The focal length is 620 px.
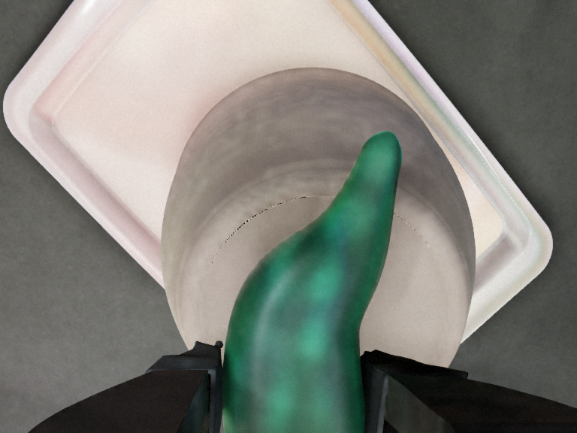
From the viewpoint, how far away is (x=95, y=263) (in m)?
0.29

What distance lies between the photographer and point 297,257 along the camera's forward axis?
0.432 ft

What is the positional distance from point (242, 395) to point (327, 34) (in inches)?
6.86

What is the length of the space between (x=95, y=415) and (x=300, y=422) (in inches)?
2.08

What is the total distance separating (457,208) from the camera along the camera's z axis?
0.19 m

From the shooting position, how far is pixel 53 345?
1.008ft

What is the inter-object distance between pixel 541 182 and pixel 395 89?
0.08 metres

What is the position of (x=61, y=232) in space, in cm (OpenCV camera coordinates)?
(-10.6, 0.8, 29.0)

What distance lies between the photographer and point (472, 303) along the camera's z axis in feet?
0.95

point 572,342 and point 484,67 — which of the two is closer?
point 484,67

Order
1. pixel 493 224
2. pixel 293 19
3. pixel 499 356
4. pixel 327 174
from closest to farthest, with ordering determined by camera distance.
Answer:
1. pixel 327 174
2. pixel 293 19
3. pixel 493 224
4. pixel 499 356

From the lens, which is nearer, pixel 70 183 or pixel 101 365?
pixel 70 183

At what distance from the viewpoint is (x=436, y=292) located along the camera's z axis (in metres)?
0.18

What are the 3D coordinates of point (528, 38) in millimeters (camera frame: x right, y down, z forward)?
(101, -75, 266)

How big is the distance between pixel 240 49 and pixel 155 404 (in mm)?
191

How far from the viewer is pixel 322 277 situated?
132 mm

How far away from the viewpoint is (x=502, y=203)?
0.921ft
